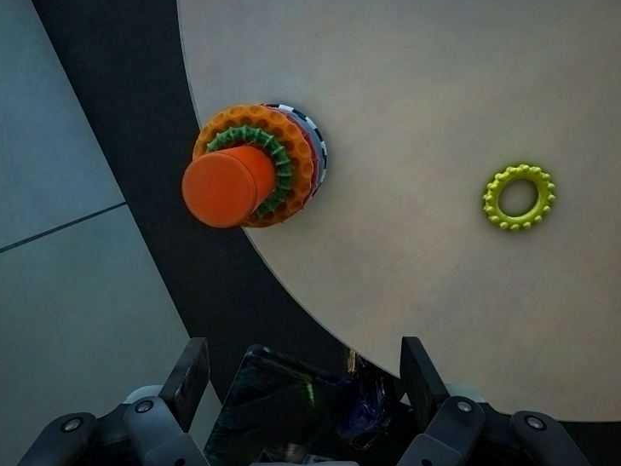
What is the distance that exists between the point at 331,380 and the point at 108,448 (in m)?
0.45

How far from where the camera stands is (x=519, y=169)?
0.34 metres

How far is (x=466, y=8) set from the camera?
313mm

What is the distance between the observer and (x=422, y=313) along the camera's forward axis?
0.41 metres

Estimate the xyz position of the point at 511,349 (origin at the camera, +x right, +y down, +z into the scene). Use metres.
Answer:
(0.242, 0.140, 0.414)

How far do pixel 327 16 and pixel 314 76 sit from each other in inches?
2.04

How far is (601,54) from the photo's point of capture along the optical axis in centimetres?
31.7

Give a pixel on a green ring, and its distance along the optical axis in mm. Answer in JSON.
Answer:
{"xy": [268, 206], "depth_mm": 240}

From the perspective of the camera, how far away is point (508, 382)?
0.43 meters

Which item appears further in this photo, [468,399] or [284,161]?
[284,161]

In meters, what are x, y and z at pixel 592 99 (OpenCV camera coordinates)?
(0.267, -0.127, 0.329)

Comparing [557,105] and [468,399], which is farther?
[557,105]

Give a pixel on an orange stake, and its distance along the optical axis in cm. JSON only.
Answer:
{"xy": [221, 181], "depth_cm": 17.6}

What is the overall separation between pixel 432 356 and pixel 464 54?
0.33 metres

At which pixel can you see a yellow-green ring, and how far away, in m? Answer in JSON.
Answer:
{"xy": [543, 197], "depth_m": 0.349}

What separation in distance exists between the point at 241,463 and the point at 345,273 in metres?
0.41

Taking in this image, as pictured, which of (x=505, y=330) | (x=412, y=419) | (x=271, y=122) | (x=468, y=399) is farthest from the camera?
(x=412, y=419)

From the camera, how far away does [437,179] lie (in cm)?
35.9

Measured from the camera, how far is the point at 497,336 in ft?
1.34

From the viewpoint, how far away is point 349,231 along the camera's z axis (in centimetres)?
38.2
